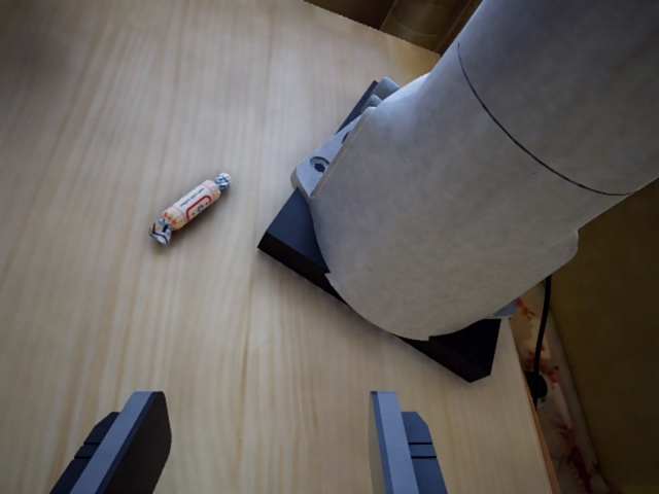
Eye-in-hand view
Calculate the distance from point (x=490, y=230) to the candy near (x=210, y=190). Report lengths in mm. Tell me briefly. -> The direct distance between point (x=490, y=230) and the candy near (x=210, y=190) works out to 171 mm.
Which of the candy near (x=210, y=190) or point (x=299, y=107) is the shorter distance from the camera? Tell me briefly. -> Depth-wise, of the candy near (x=210, y=190) and point (x=299, y=107), the nearer is the candy near (x=210, y=190).
What's the camera's distance to point (x=366, y=19)? Report lengths in mm. Tell me briefly. -> From the lens, point (x=366, y=19) is about 743 mm away.
Point (x=64, y=409) and point (x=593, y=381): which is further from the camera? Tell me briefly. -> Between point (x=64, y=409) and point (x=593, y=381), the greater distance from the camera belongs to point (x=593, y=381).
Depth check: which is nearer the camera, point (x=490, y=230) or point (x=295, y=219)? Tell me briefly. -> Of point (x=490, y=230) and point (x=295, y=219), the shallower in depth is point (x=490, y=230).
